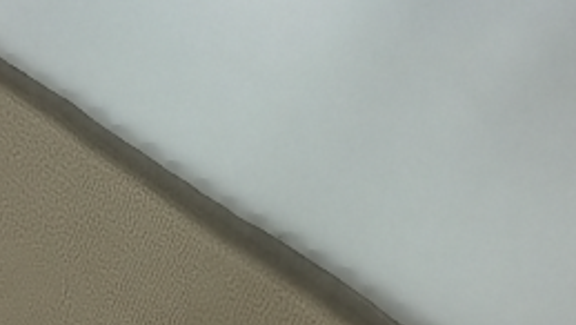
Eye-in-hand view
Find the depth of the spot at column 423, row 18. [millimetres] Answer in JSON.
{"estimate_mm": 232}
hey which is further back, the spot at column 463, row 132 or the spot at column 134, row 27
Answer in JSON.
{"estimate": "spot at column 134, row 27"}
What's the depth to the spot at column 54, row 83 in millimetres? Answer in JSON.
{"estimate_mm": 303}
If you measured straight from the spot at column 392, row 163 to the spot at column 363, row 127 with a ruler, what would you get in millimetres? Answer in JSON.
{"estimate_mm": 16}
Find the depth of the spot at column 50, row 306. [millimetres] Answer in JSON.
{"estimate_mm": 288}
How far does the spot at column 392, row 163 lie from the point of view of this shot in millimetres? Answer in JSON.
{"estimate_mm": 233}
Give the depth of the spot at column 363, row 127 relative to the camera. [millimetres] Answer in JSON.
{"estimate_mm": 238}
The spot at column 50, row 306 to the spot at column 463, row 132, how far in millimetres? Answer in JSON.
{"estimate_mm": 186}
